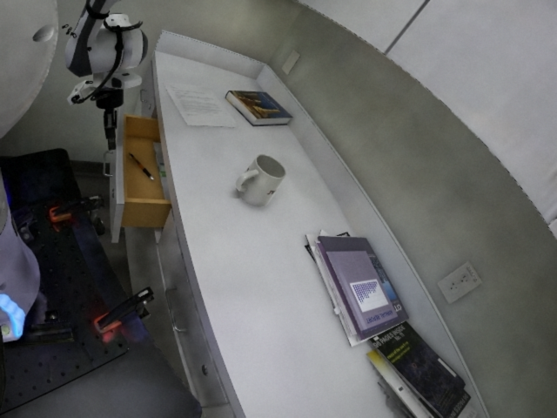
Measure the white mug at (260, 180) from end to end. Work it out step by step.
True size ≈ 13.7 cm
Opposite edges: (244, 201), (277, 161)
Size in pixels = √((277 - 244)² + (201 - 161)²) = 52 px
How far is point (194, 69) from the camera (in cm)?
112.2
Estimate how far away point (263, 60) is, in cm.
136.2
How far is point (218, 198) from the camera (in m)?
0.673
